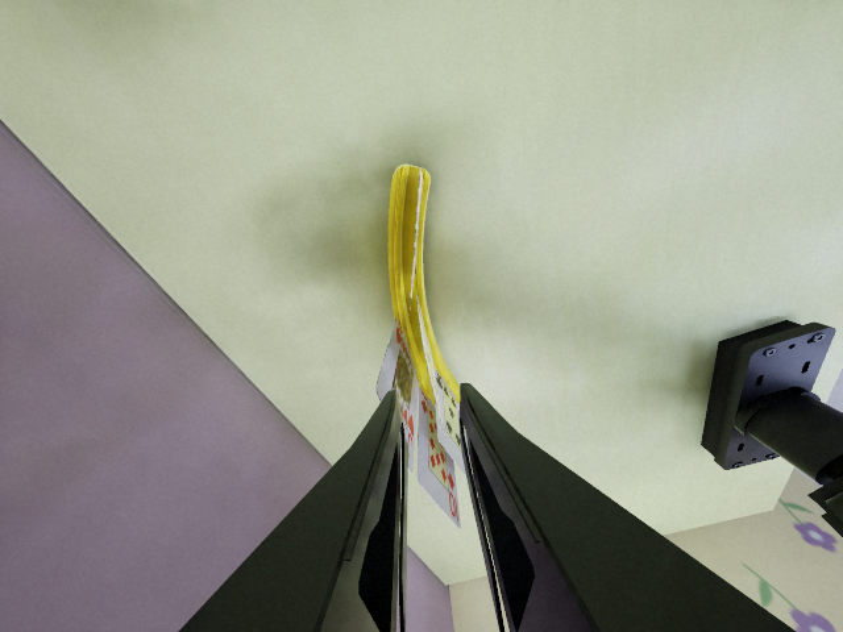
Of the point at 269,174 and the point at 370,195, which do my fingertips lie closer to?

The point at 370,195.

Is the point at 232,361 positioned to the left or right of the gripper in this frame?

Left.

How much more must the gripper move forward for its fingers to be level with the point at 232,361? Measure in cm.

Approximately 13.3 centimeters.

